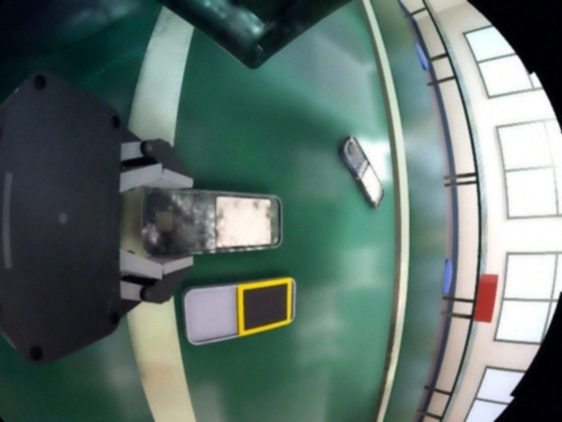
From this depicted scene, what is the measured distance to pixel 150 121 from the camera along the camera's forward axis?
16.4 centimetres

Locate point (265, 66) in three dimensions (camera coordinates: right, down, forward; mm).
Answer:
(-18, -166, 242)

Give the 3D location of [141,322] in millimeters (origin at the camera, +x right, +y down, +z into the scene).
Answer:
(-109, 87, 151)

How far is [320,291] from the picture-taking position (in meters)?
0.28

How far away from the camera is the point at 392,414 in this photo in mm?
459

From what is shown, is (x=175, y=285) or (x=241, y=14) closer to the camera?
(x=241, y=14)

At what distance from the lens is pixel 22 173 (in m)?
0.03

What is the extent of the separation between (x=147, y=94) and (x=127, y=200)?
0.09 metres

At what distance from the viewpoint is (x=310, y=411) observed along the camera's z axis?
262mm

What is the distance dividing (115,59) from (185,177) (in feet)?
0.44

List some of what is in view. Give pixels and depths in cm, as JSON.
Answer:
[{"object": "yellow framed handset", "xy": [198, 303], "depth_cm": 17.8}]

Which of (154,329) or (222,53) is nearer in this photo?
(154,329)

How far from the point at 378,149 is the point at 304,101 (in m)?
0.18

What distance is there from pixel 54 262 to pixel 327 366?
1.119 feet

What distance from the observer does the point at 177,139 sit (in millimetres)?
182

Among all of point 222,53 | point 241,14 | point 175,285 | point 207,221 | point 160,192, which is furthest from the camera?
point 222,53

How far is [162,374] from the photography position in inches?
6.05

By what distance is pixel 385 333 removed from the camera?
38.8cm
